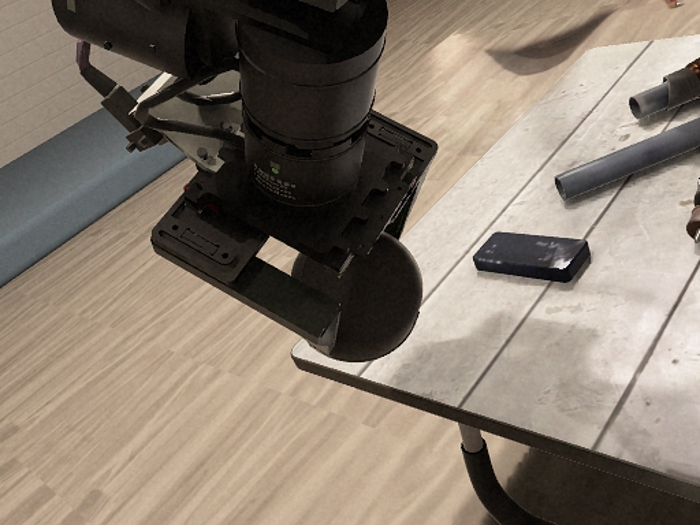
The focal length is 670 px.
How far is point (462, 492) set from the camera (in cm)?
75.1

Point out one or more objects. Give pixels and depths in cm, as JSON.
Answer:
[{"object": "dark small case", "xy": [505, 249], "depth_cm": 55.0}]

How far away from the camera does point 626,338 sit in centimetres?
43.9

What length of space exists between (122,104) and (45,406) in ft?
3.53

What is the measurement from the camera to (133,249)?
1.76 m

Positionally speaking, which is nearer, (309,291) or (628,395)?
(309,291)

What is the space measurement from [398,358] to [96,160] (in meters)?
1.95

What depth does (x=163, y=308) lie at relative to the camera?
1411mm

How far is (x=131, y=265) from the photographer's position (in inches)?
65.76

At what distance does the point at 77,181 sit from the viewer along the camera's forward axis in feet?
6.83

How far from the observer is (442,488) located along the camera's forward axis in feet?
2.51

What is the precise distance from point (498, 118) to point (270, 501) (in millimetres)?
1052

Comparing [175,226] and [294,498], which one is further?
[294,498]

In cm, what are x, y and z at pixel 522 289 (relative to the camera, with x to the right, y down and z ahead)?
(13.4, 2.1, 52.2)

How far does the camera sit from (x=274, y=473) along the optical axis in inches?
34.94

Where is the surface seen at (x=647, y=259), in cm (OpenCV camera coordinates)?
(21.9, -0.3, 49.5)

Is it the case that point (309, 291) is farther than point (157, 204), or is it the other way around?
point (157, 204)

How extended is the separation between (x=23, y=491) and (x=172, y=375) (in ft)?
0.94
